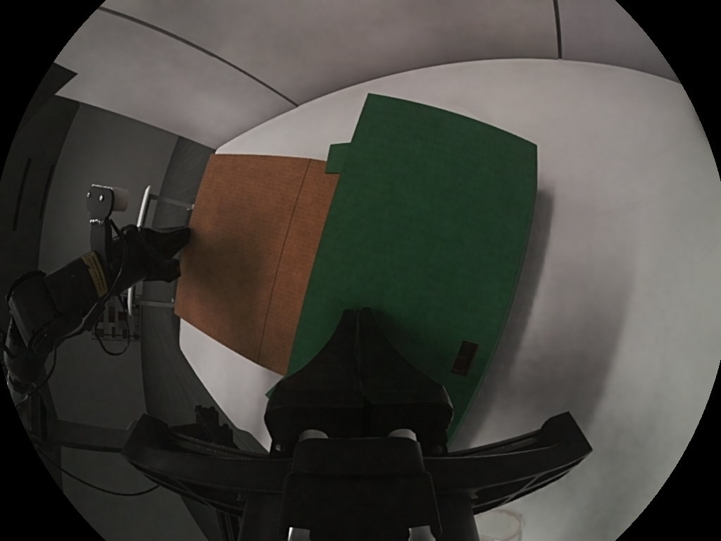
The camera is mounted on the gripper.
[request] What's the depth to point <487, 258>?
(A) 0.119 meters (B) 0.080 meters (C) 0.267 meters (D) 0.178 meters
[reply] (A) 0.119 meters
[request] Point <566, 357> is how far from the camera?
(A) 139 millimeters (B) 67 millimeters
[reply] (A) 139 millimeters
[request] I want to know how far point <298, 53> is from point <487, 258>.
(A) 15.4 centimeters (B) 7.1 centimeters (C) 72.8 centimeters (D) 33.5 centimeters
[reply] (D) 33.5 centimeters
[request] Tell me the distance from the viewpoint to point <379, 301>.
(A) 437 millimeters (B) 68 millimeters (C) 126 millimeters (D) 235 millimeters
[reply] (C) 126 millimeters
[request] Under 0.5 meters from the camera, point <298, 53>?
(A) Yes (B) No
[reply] (A) Yes
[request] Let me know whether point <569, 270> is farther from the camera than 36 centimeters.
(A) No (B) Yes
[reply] (A) No
